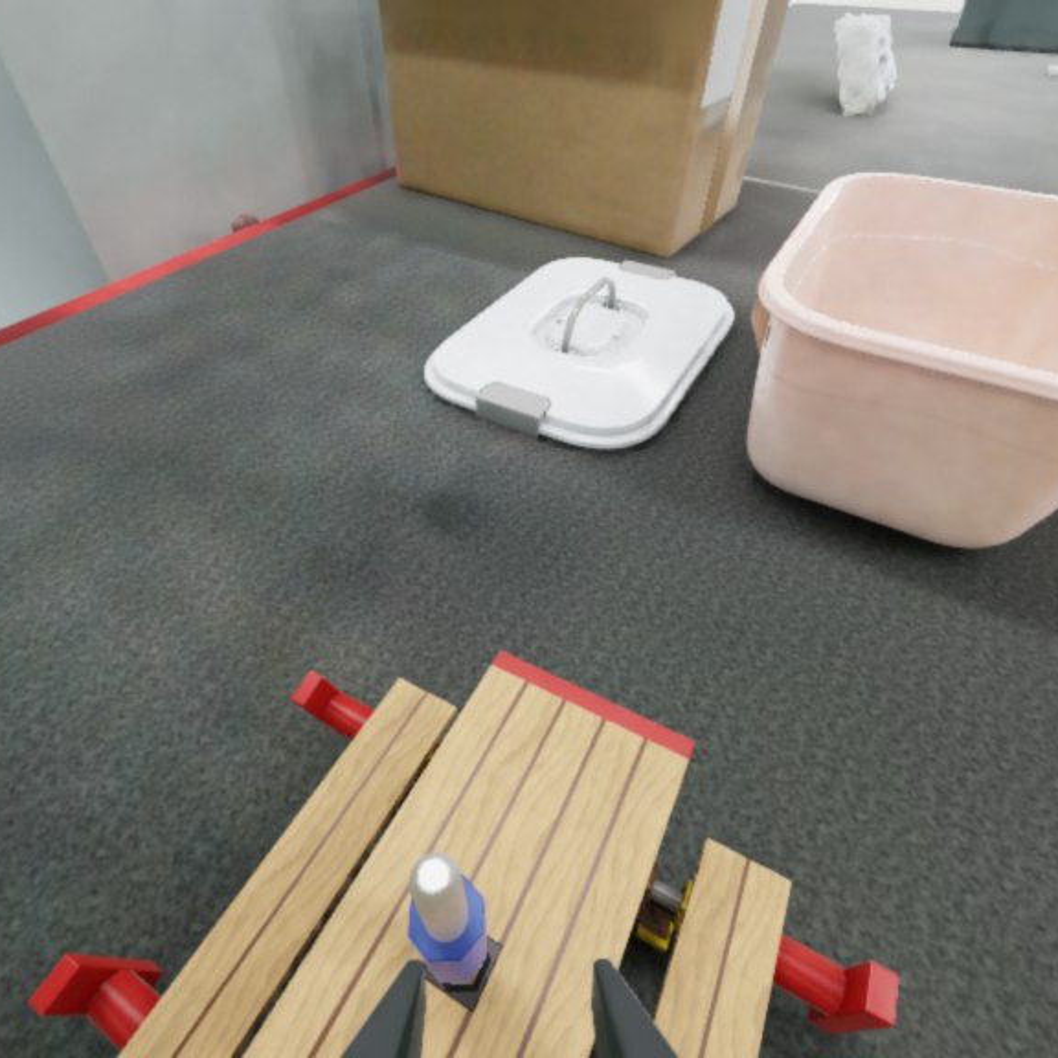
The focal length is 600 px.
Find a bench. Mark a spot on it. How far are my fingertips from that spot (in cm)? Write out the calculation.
Where the fingertips would meet: at (509, 997), depth ≈ 10.0 cm
Bench: at (704, 981), depth ≈ 19.8 cm
Ahead = object depth - fingertip depth = 19.8 - 10.0 = 9.8 cm
Right of the fingertips ≈ 6.5 cm
Down from the fingertips ≈ 7.1 cm
Total distance = √(ahead² + right² + down²) = √(9.8² + 6.5² + 7.1²) = 13.7 cm
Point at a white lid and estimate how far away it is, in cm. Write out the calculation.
Location: (603, 324)
Edge pixels: (483, 310), (692, 385)
Size in the image = √((692 - 483)² + (385 - 310)²) = 222 px
True size ≈ 21.9 cm
Distance from the camera = focal length · true size / size in the image = 600 · 21.9 / 222 = 59.2 cm
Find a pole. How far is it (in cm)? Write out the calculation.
Location: (461, 943)
Edge pixels: (410, 918), (486, 918)
Size in the image = 486 - 410 = 76 px
True size ≈ 1.5 cm
Distance from the camera = focal length · true size / size in the image = 600 · 1.5 / 76 = 11.8 cm
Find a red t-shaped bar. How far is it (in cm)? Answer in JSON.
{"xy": [816, 981], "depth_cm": 20.4}
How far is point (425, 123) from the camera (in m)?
0.825
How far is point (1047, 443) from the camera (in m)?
0.315
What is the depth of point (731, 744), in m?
0.314
